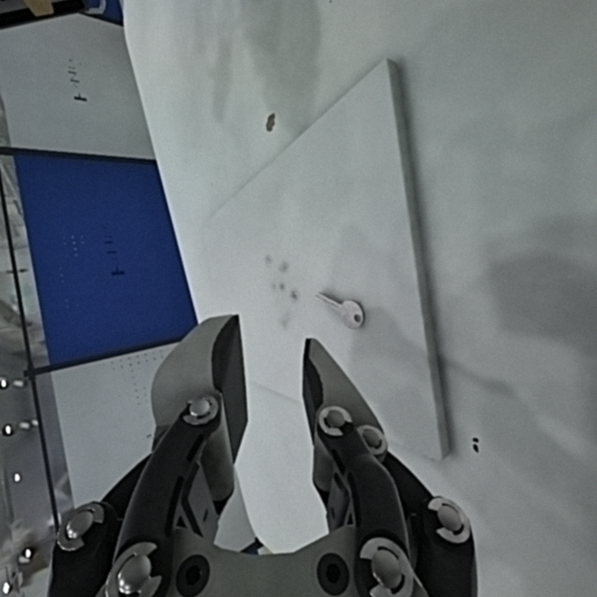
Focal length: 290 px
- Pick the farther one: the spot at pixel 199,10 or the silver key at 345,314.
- The spot at pixel 199,10.
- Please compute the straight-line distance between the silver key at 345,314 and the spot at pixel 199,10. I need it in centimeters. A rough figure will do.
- 36 cm.
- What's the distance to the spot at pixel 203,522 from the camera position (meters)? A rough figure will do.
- 0.08 m.
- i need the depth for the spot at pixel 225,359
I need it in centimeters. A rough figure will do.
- 9 cm.
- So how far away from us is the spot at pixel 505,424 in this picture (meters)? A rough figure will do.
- 0.13 m.
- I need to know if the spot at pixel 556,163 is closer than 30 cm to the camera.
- Yes.
